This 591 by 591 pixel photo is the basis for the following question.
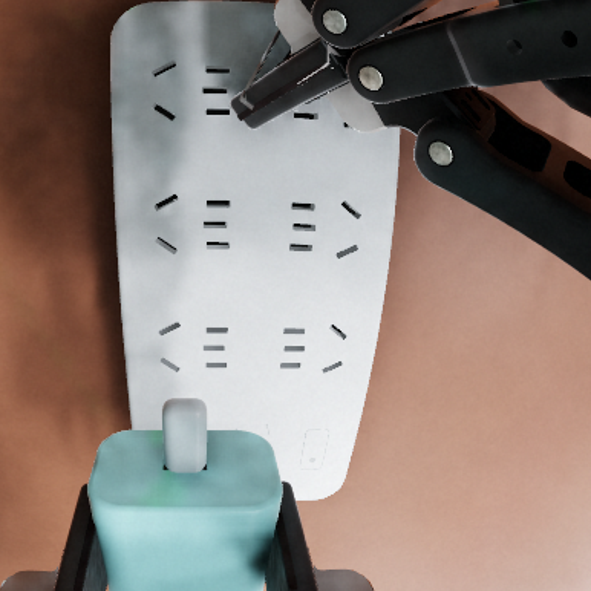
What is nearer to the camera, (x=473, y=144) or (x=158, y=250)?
(x=473, y=144)

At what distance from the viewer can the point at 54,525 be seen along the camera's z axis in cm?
19.0

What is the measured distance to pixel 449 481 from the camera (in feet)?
0.739

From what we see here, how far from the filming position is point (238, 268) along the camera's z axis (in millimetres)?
136

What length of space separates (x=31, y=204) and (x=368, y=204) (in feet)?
0.384

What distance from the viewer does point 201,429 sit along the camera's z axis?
84mm

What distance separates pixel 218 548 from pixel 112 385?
4.25 inches

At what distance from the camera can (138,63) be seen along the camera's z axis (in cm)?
11.1

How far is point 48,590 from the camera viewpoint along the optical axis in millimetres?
62

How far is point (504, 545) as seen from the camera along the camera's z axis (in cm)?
26.6

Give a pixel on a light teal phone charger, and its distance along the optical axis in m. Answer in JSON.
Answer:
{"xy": [159, 506], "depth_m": 0.076}

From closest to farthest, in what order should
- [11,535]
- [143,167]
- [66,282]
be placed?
1. [143,167]
2. [66,282]
3. [11,535]

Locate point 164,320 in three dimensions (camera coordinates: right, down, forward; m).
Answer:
(-0.042, 0.008, 0.136)

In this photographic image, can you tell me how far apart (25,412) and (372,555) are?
0.217m

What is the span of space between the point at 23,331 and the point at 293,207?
11.6 cm

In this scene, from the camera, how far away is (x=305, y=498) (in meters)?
0.174

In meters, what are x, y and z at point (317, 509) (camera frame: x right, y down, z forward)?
(0.016, 0.111, 0.214)

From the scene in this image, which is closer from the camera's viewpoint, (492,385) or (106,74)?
(106,74)
